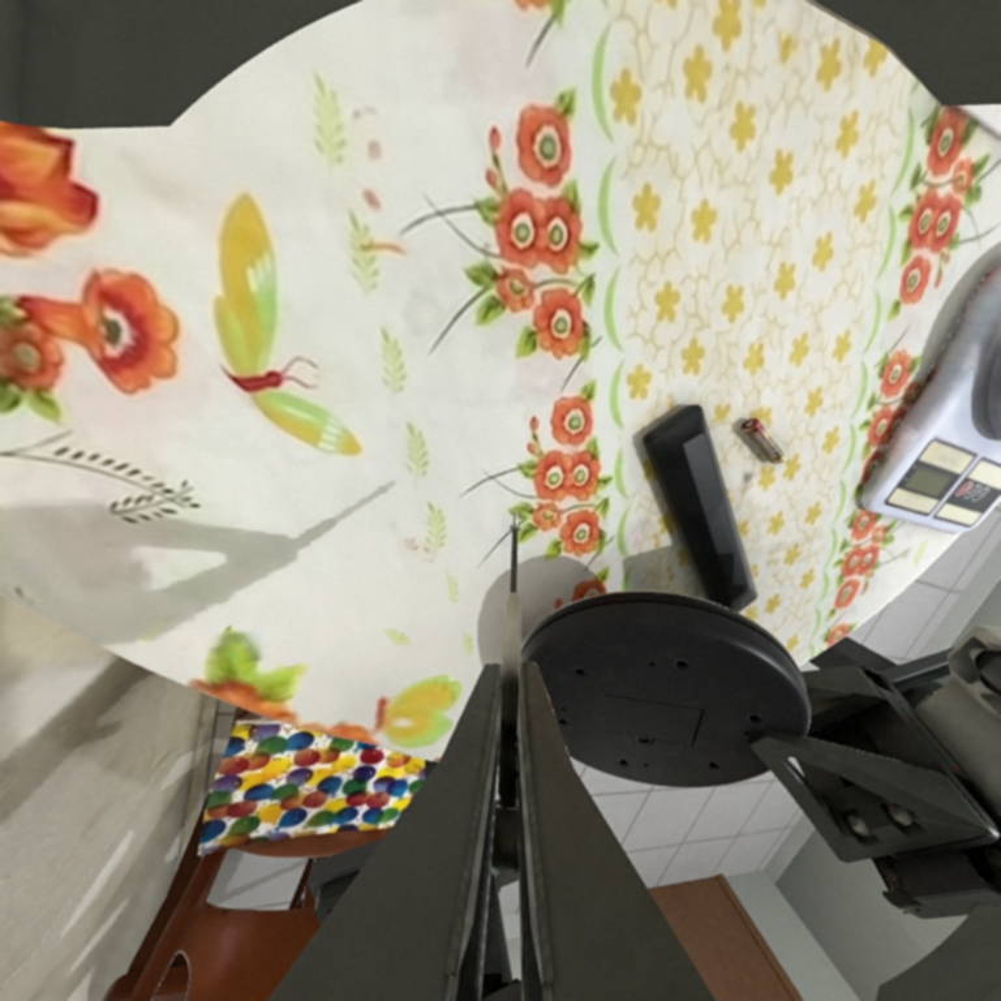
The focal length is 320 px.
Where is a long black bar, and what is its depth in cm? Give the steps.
Location: (704, 527)
Edges: (673, 521), (731, 502)
Apparent size = sqrt((731 - 673)^2 + (521 - 502)^2) = 61 px
True size: about 3.9 cm
Distance = focal length * true size / apparent size = 320 * 3.9 / 61 = 20.5 cm
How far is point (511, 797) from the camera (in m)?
0.078
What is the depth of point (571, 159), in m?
0.148
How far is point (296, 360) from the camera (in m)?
0.145
